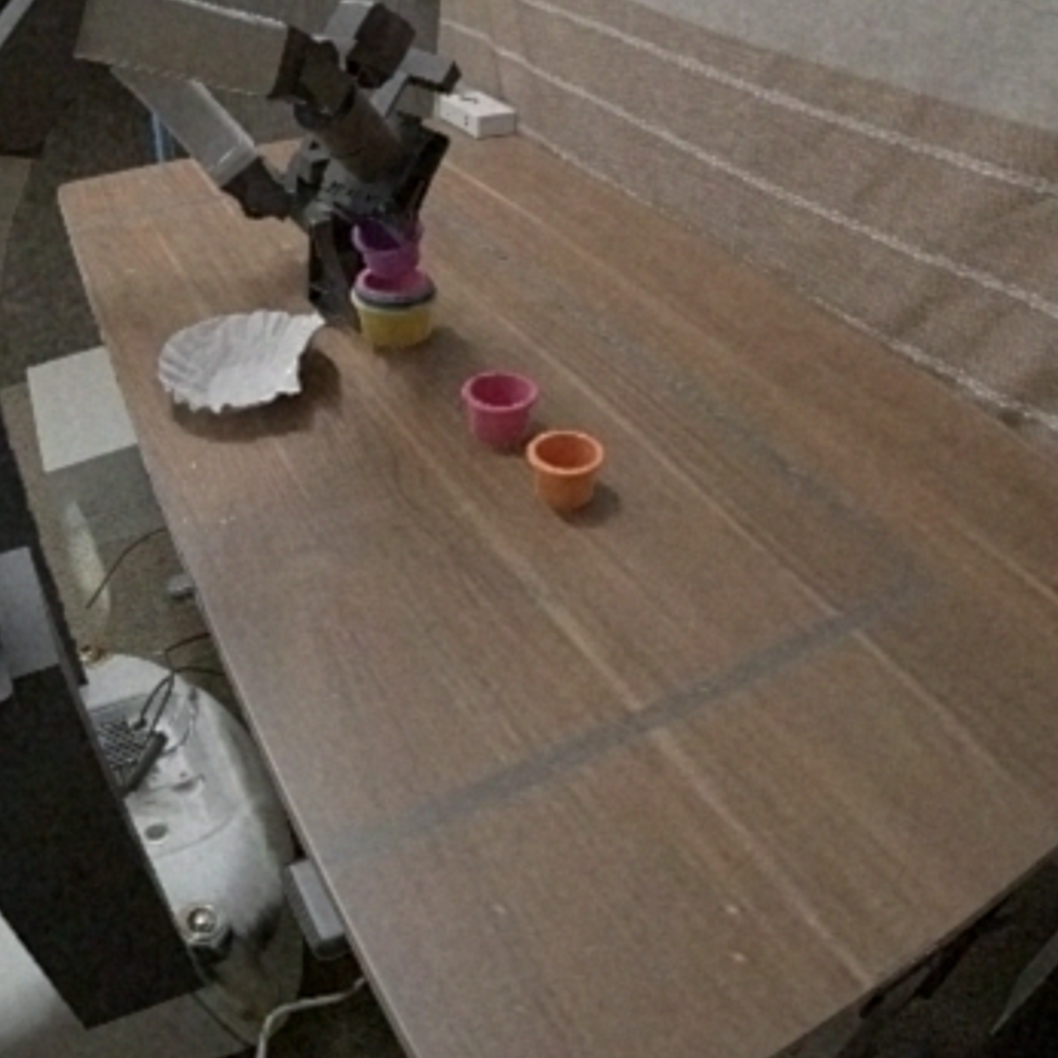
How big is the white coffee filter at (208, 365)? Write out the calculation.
True size ≈ 13.7 cm
Edges: (159, 373), (299, 353)
Size in the image = √((299 - 159)² + (373 - 353)²) = 141 px
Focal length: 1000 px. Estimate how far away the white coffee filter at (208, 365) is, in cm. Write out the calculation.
Depth = focal length · true size / size in the image = 1000 · 13.7 / 141 = 97.2 cm
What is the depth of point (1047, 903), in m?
1.334
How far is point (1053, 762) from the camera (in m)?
0.559
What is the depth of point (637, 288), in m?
1.114
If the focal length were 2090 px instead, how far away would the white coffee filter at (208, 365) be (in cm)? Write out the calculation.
Depth = focal length · true size / size in the image = 2090 · 13.7 / 141 = 203.1 cm
